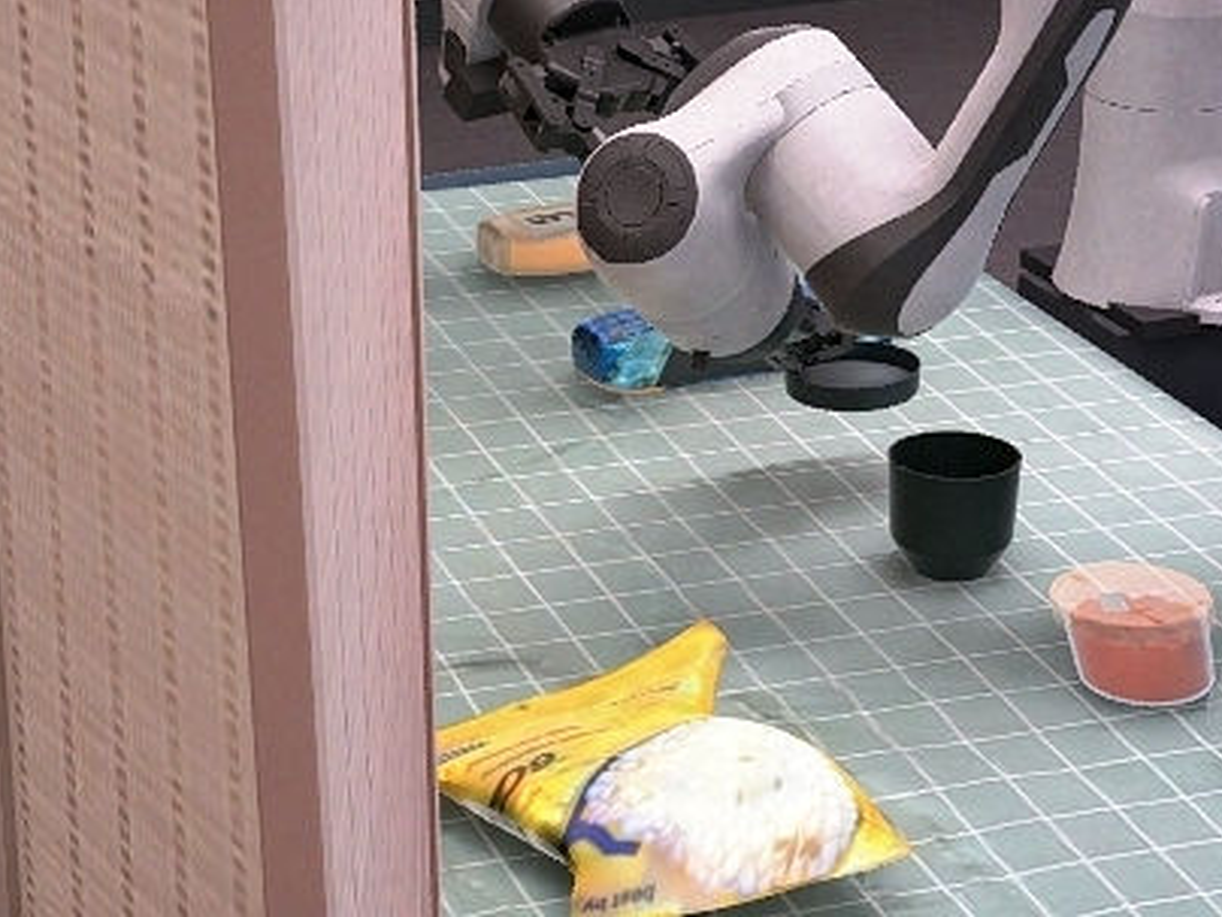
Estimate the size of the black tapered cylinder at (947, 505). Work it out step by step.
Physical size: about 7.2 cm
Edges: (889, 505), (1015, 505)
Apparent size = 1015 - 889 = 126 px
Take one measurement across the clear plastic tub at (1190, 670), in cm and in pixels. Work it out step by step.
Physical size: about 7.2 cm
Edges: (1076, 668), (1212, 668)
Apparent size = 1212 - 1076 = 136 px
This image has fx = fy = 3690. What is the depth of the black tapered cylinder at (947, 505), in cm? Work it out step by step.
Depth = focal length * physical size / apparent size = 3690 * 7.2 / 126 = 210.9 cm
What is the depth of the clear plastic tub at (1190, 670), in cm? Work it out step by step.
Depth = focal length * physical size / apparent size = 3690 * 7.2 / 136 = 195.4 cm
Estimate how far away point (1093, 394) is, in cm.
240.1
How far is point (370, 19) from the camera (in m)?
1.140
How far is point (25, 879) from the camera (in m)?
1.850
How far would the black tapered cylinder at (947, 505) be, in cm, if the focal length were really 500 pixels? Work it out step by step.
Depth = focal length * physical size / apparent size = 500 * 7.2 / 126 = 28.6 cm
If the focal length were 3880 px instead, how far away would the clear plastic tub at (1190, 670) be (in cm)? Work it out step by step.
Depth = focal length * physical size / apparent size = 3880 * 7.2 / 136 = 205.4 cm
